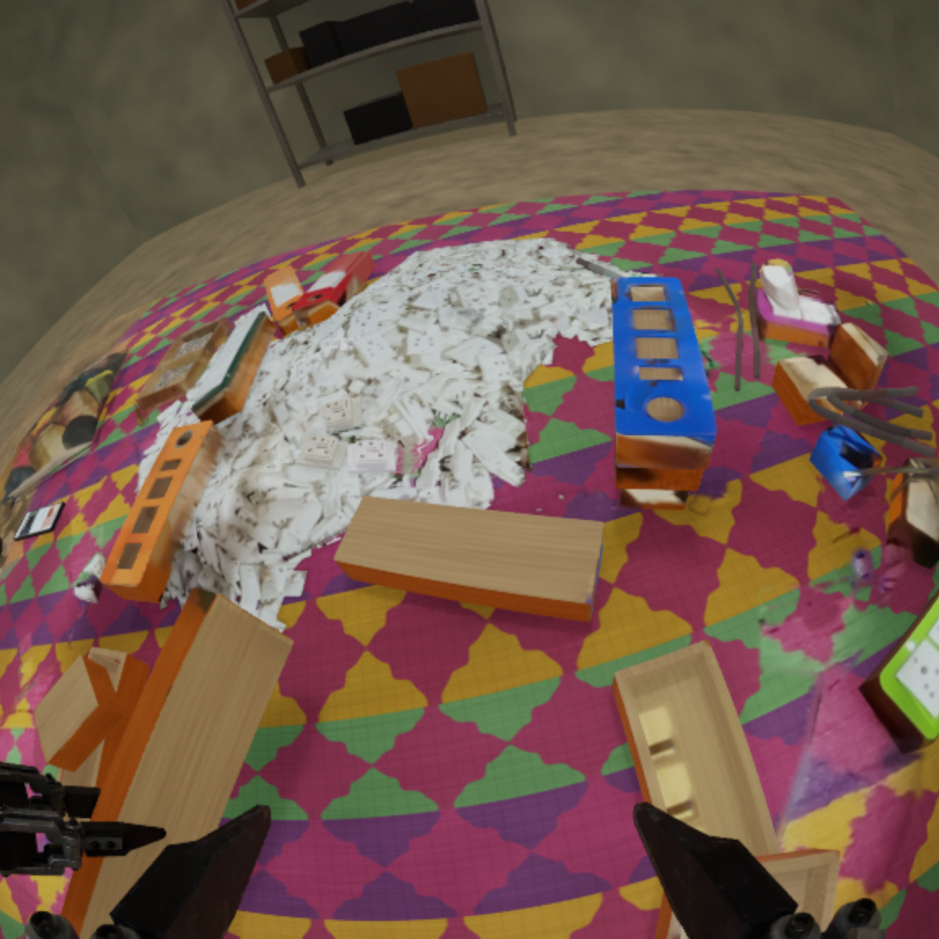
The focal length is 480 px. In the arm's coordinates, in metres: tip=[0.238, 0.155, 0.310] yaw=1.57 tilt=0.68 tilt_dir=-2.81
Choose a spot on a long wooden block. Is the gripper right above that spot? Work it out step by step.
Long wooden block: pixel (563, 587)
Going straight down, the gripper lands at: (528, 802)
Error right in the picture ≈ 0.042 m
Error up in the picture ≈ 0.163 m
Picture right, in the arm's axes = (cos(yaw), sin(yaw)) = (cos(1.57), sin(1.57)) = (0.001, 1.000)
Picture up, in the arm's axes = (-sin(yaw), cos(yaw)) = (-1.000, 0.001)
Move = error right · picture right + error up · picture up = 0.042 · (0.001, 1.000) + 0.163 · (-1.000, 0.001) = (-0.163, 0.042) m
Goal = tip + move = (0.238, 0.155) + (-0.163, 0.042) = (0.075, 0.197) m
Distance to move = √((-0.163)² + 0.042²) = 0.168 m
Lined up (within 0.02 m)? 0.168 ≥ 0.02, so no
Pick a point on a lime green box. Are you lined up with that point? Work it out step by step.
Lime green box: pixel (921, 692)
Going straight down, the gripper lands at: (528, 802)
Error right in the picture ≈ 0.316 m
Error up in the picture ≈ 0.001 m
Picture right, in the arm's axes = (cos(yaw), sin(yaw)) = (cos(1.57), sin(1.57)) = (0.001, 1.000)
Picture up, in the arm's axes = (-sin(yaw), cos(yaw)) = (-1.000, 0.001)
Move = error right · picture right + error up · picture up = 0.316 · (0.001, 1.000) + 0.001 · (-1.000, 0.001) = (-0.001, 0.316) m
Goal = tip + move = (0.238, 0.155) + (-0.001, 0.316) = (0.237, 0.471) m
Distance to move = √((-0.001)² + 0.316²) = 0.316 m
Lined up (within 0.02 m)? 0.316 ≥ 0.02, so no
